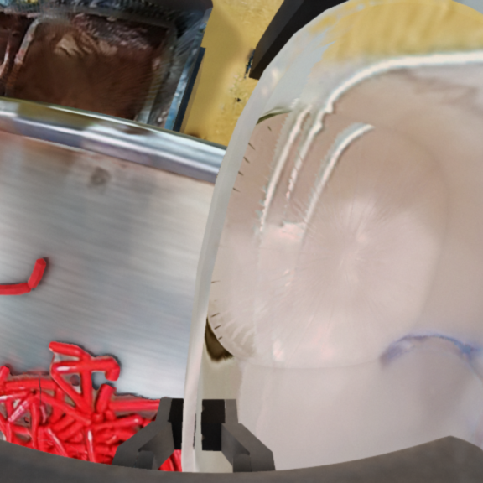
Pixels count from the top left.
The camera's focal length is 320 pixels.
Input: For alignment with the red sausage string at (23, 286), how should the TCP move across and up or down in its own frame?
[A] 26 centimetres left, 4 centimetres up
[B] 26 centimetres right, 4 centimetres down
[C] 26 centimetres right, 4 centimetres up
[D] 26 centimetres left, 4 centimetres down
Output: D
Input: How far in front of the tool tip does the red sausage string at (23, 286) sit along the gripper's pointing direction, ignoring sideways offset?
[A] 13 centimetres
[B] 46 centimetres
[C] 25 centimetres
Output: C
